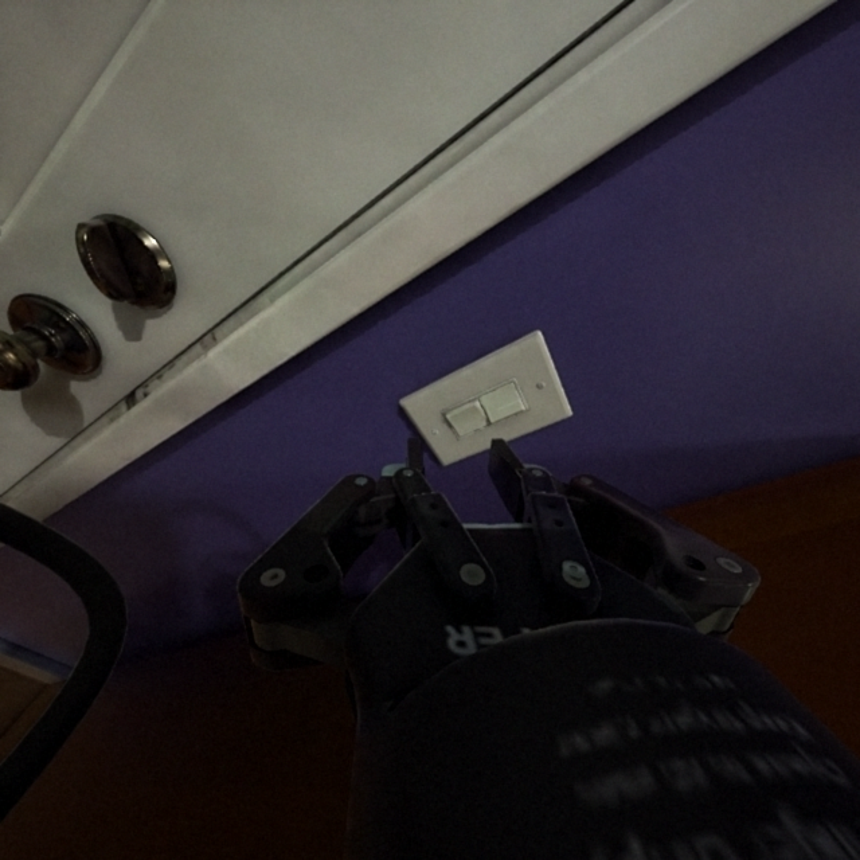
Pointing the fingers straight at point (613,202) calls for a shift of 10.4 centimetres to the right and 13.6 centimetres up.
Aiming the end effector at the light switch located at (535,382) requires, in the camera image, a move up.
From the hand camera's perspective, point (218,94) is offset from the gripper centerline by 18.9 centimetres up.
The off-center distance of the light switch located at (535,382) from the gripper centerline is 7.7 centimetres to the right.
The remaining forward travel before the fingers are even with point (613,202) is 6.2 centimetres.
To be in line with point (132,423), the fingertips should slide 27.6 centimetres to the left.
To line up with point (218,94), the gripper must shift left.
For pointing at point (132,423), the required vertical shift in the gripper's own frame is down.
